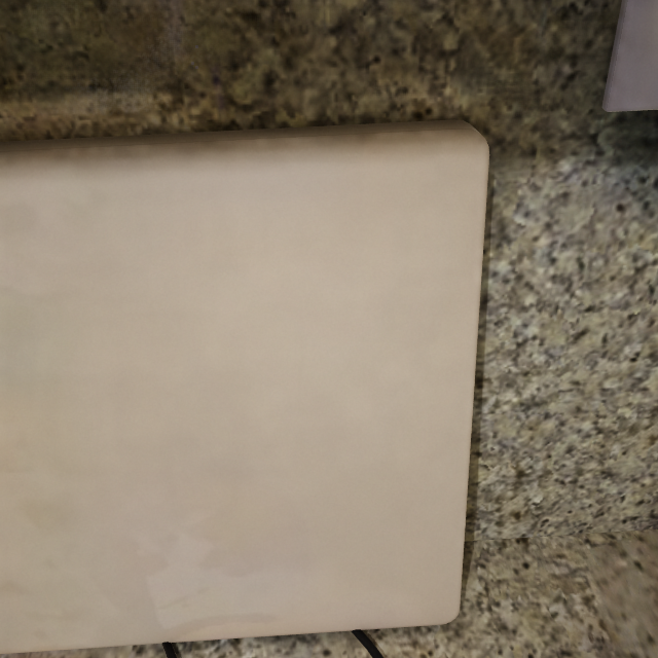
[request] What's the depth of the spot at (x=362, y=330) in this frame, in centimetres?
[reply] 41.2 cm.
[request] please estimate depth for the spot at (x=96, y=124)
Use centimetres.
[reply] 37.8 cm.
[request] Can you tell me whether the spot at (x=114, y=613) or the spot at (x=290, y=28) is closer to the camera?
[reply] The spot at (x=290, y=28).
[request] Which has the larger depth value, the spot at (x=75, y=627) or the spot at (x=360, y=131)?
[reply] The spot at (x=75, y=627).
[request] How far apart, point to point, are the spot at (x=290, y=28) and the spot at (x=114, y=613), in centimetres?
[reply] 39.9 cm.
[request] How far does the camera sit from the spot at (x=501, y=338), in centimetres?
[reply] 47.4 cm.
